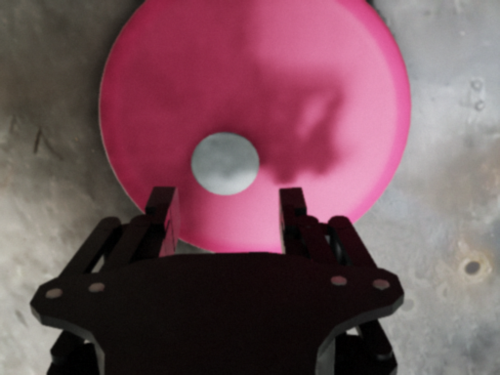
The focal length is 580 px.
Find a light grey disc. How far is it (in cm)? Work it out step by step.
Location: (232, 173)
Endpoints: (191, 163), (259, 163)
Size in pixels = 259 - 191 = 68 px
Physical size ≈ 2.7 cm
Distance = focal length * physical size / size in pixels = 580 * 2.7 / 68 = 23.0 cm
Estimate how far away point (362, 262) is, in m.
0.16
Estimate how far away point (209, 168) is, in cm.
23.3
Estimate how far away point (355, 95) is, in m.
0.22
